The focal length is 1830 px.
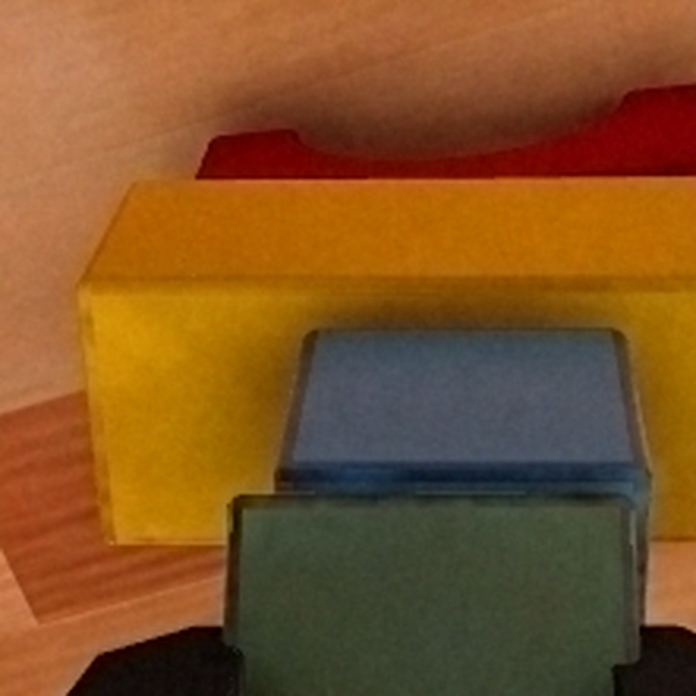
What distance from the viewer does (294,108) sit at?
0.222 meters

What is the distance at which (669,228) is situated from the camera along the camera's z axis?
0.177 metres

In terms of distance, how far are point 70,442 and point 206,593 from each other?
2.8 centimetres

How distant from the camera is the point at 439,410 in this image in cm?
15.2

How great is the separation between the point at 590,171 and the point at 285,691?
0.084 m

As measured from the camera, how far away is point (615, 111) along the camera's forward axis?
211 mm

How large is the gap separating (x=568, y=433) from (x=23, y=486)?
0.116 meters

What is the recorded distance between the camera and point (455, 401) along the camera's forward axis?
154mm

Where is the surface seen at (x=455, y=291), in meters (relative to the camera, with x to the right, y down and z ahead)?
(0.010, -0.005, 0.168)

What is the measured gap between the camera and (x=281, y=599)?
131 millimetres

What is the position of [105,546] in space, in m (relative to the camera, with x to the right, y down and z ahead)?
(-0.033, 0.027, 0.249)

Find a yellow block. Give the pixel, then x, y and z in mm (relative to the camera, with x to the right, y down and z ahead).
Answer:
[225,335], at (-11, -1, 171)

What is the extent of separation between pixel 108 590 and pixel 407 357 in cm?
10.3

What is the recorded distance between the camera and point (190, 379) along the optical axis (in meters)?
0.173

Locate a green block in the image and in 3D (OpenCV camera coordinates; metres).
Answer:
[382,634], at (0.002, 0.020, 0.129)

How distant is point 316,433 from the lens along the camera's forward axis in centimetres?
14.9
